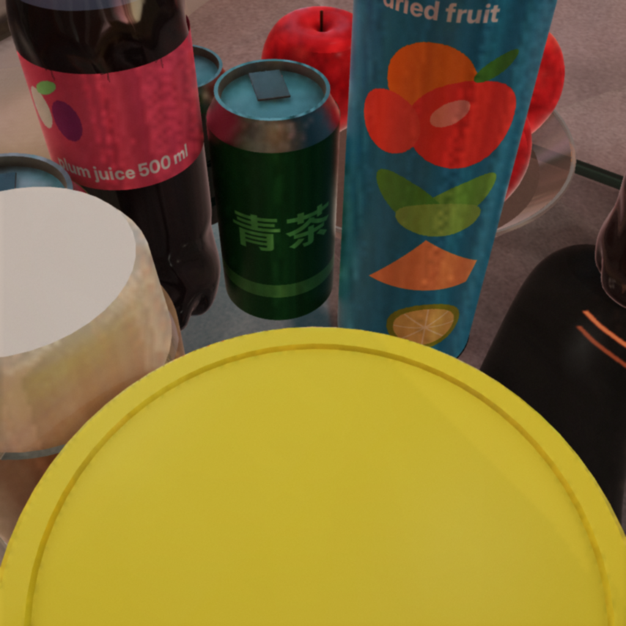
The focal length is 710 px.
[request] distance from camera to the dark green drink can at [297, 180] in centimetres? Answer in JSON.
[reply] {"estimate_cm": 29.8}
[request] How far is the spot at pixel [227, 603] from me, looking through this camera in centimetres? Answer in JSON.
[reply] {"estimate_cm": 7.6}
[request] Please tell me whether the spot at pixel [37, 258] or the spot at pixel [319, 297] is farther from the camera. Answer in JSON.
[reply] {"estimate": "spot at pixel [319, 297]"}
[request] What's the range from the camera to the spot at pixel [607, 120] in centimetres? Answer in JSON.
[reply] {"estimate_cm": 120.2}
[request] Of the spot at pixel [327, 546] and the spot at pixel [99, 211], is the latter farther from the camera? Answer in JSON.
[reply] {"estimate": true}
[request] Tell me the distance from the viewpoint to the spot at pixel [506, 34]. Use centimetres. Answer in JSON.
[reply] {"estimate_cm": 21.9}
